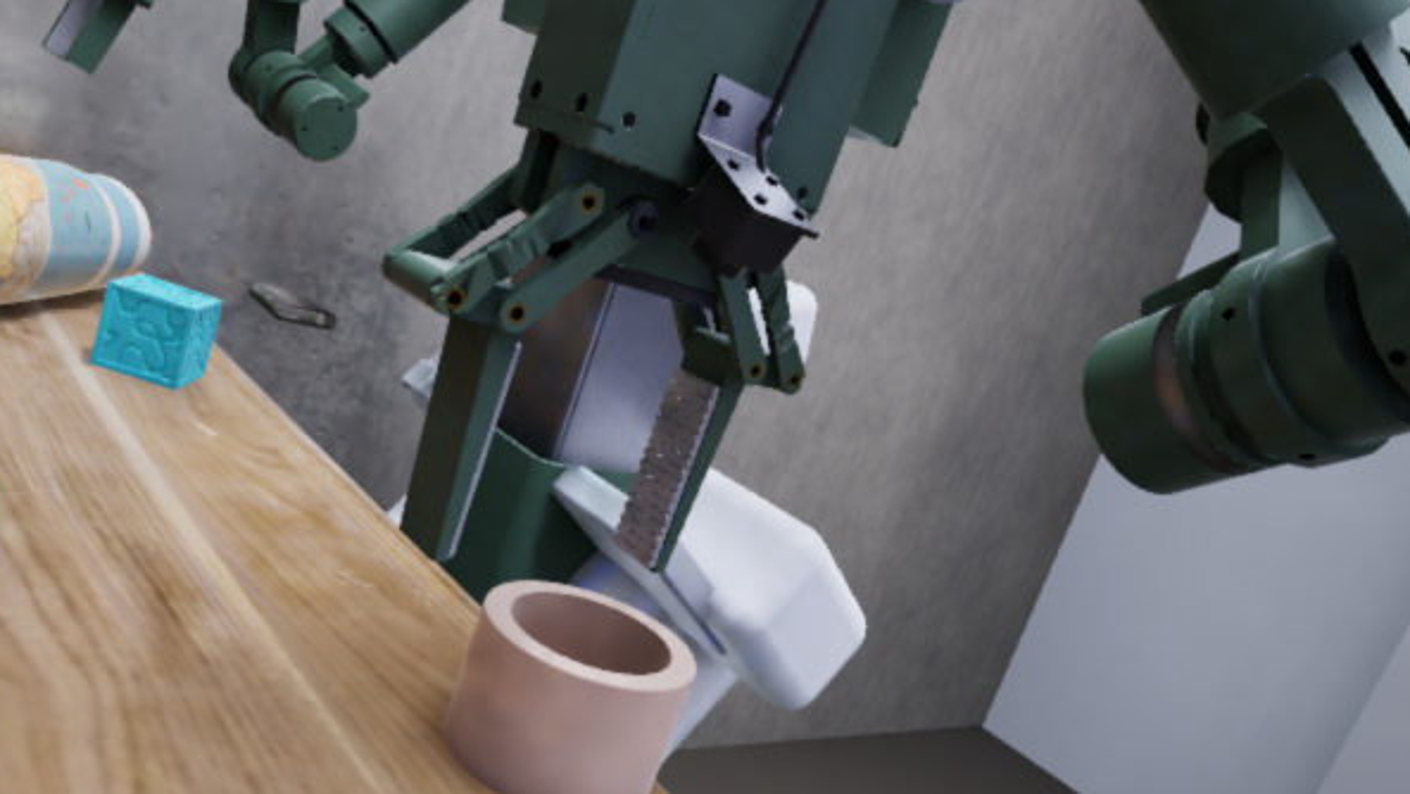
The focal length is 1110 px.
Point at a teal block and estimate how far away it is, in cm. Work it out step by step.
Location: (146, 338)
Endpoints: (100, 313), (211, 348)
Span in the image = √((211 − 100)² + (348 − 313)²) = 116 px
Physical span ≈ 6.8 cm
Distance from the camera = focal length × physical span ÷ span in the image = 1110 × 6.8 ÷ 116 = 65.1 cm
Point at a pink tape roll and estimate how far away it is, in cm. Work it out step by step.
Location: (614, 695)
Endpoints: (461, 666), (672, 736)
Span in the image = √((672 − 461)² + (736 − 666)²) = 222 px
Physical span ≈ 7.7 cm
Distance from the camera = focal length × physical span ÷ span in the image = 1110 × 7.7 ÷ 222 = 38.5 cm
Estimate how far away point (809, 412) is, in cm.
223.7
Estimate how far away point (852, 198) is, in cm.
208.7
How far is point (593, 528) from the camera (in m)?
0.832
